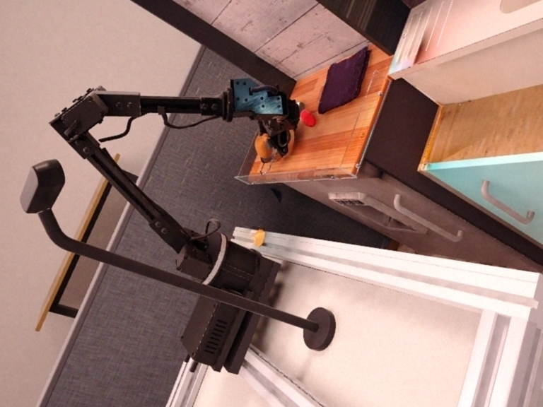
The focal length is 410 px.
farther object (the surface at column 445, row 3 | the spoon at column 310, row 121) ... the spoon at column 310, row 121
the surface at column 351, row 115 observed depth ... 67.0 centimetres
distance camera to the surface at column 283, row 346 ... 64.9 centimetres
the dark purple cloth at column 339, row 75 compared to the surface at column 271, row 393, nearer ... the surface at column 271, row 393
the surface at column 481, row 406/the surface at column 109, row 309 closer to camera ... the surface at column 481, row 406
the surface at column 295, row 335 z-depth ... 63.4 centimetres
